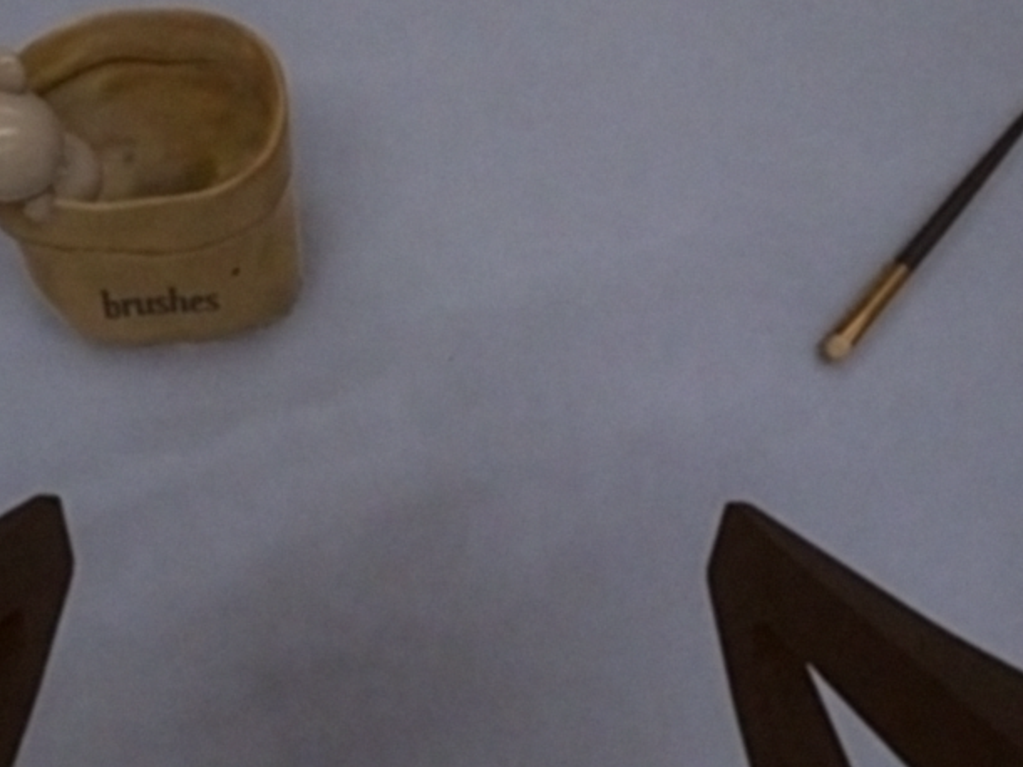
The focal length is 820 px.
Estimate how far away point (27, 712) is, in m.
0.103
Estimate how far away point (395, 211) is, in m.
0.284
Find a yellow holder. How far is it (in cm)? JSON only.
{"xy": [148, 129], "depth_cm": 26.1}
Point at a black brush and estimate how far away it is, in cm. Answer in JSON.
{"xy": [834, 345], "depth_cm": 25.5}
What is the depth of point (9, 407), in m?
0.249
